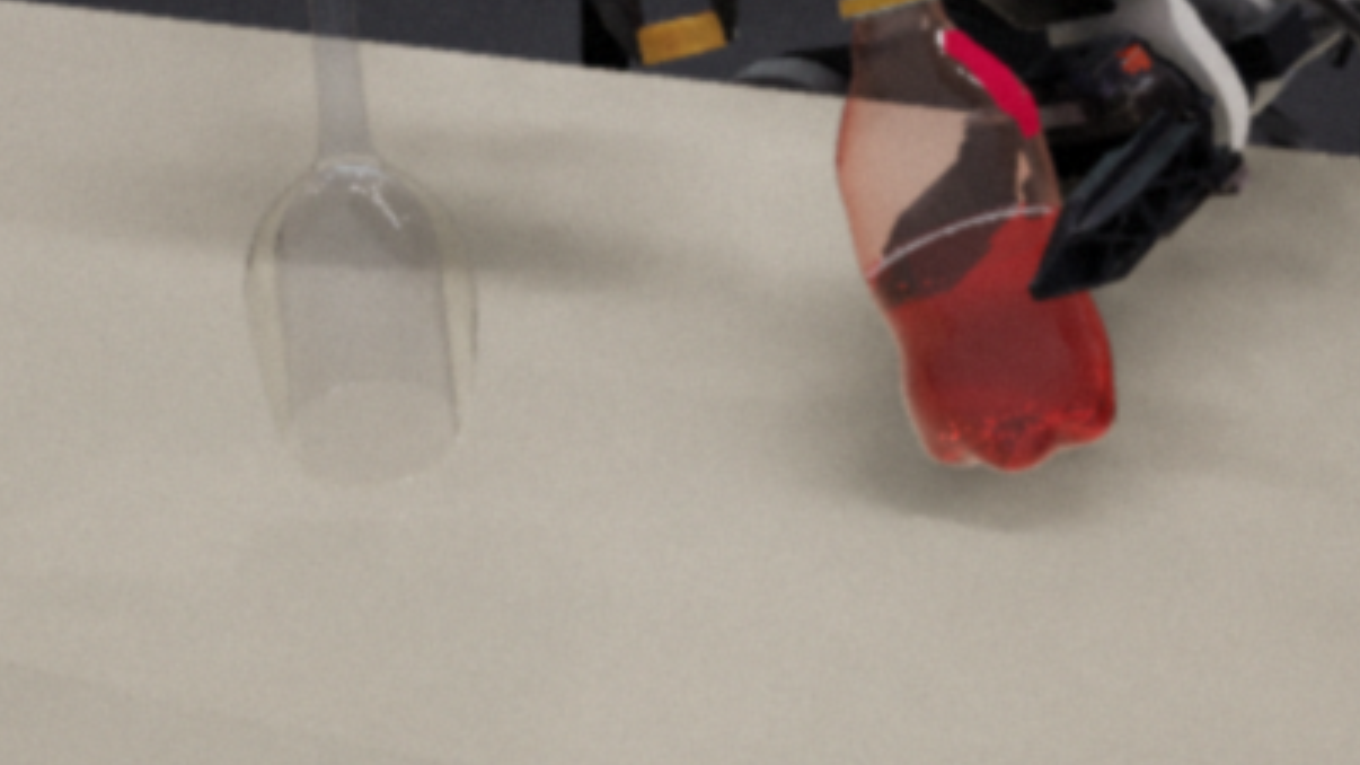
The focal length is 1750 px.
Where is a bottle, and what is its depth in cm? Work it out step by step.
Position in the image: (945, 231)
Endpoints: (853, 242), (1054, 178)
Size in the image = sqrt((1054 - 853)^2 + (242 - 178)^2) = 211 px
Actual size: about 6.0 cm
Distance = focal length * actual size / size in the image = 1750 * 6.0 / 211 = 49.8 cm
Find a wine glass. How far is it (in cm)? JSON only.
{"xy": [353, 265], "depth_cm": 49.6}
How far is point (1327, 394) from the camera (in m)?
0.569
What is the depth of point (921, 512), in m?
0.522
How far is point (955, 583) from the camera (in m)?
0.495
